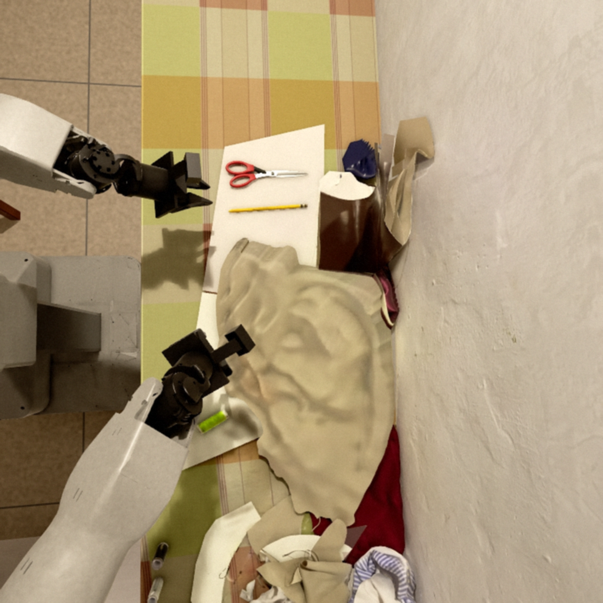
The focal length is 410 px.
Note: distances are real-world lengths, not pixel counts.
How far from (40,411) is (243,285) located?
0.860 metres

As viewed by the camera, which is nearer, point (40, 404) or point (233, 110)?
point (233, 110)

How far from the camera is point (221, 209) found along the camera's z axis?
927 mm

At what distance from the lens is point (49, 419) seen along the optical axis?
1503 millimetres

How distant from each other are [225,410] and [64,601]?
48.2cm

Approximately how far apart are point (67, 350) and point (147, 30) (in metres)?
0.803

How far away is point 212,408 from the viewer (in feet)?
2.890

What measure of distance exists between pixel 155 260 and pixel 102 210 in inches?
34.78

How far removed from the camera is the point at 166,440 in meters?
0.516

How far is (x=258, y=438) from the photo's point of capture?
2.927ft

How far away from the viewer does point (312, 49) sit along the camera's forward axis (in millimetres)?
1004

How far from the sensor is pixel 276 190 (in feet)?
3.123

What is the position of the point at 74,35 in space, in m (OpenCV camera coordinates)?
(-0.913, -1.068, 1.658)

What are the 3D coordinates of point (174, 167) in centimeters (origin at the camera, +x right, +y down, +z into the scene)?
(-21.0, -22.2, 68.3)

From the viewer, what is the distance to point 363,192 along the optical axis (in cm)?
93.7

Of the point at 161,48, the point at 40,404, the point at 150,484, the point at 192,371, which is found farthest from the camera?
the point at 40,404

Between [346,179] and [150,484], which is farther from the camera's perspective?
[346,179]
